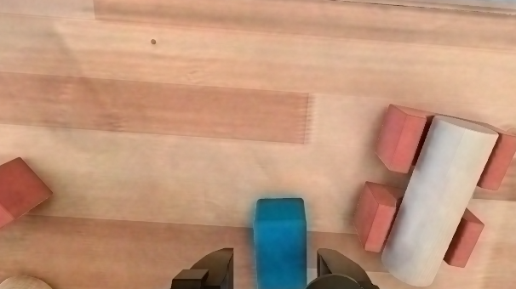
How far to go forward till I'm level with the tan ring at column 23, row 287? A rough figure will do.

4 centimetres

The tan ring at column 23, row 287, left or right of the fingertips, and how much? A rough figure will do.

left 17 centimetres

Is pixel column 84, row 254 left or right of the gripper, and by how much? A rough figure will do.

left 13 centimetres

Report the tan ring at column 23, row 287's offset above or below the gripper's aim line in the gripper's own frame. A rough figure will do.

down 2 centimetres

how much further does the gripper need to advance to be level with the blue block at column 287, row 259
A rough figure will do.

1 centimetre

